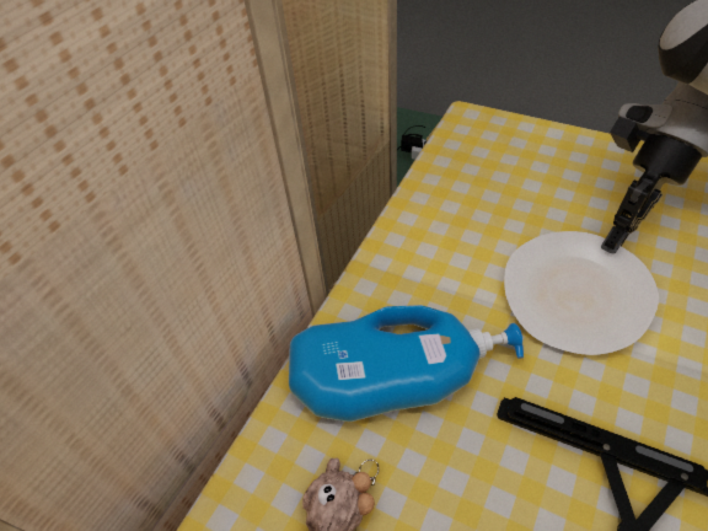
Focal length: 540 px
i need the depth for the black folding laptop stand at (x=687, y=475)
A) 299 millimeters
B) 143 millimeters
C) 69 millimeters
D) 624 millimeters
D) 624 millimeters
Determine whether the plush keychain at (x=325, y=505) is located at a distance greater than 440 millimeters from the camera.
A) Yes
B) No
A) Yes
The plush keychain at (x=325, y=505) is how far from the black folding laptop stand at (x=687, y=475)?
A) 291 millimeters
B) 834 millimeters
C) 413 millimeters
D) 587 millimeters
C) 413 millimeters
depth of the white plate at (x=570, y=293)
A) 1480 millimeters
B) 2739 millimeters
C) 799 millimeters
C) 799 millimeters
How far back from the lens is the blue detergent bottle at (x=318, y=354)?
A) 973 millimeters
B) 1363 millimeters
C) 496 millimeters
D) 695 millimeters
D) 695 millimeters
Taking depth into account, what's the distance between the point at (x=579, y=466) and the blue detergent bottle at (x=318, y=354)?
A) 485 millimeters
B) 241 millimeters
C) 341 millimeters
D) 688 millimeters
C) 341 millimeters
